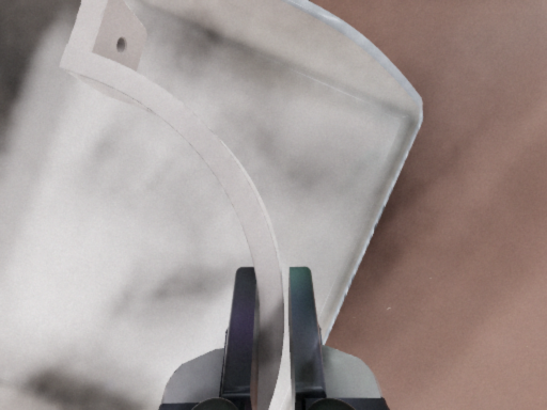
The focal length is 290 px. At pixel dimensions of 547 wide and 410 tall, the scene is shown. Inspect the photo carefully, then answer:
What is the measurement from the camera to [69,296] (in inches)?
7.28

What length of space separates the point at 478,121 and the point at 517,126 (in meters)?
0.028

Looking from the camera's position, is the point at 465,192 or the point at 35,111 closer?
the point at 35,111

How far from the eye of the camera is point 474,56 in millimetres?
202

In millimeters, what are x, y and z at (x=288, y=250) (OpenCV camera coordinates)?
(10, 28, 182)

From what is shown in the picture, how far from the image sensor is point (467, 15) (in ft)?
0.657

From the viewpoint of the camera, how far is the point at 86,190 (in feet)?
0.591

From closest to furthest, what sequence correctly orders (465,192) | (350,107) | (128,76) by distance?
(128,76) → (350,107) → (465,192)

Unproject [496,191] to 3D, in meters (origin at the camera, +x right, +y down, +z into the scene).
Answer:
(0.157, -0.009, 0.206)

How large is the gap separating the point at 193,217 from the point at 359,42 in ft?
0.420

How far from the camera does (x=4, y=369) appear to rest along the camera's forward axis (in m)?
0.189

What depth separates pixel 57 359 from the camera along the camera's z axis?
7.39 inches

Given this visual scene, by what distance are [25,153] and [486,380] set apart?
1.140 feet

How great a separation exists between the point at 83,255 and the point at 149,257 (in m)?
0.041

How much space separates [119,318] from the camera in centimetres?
18.6

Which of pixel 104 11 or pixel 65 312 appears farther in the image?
pixel 65 312

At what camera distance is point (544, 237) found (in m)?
0.208

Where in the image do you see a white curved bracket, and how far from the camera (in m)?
(102, 51), 0.087 m
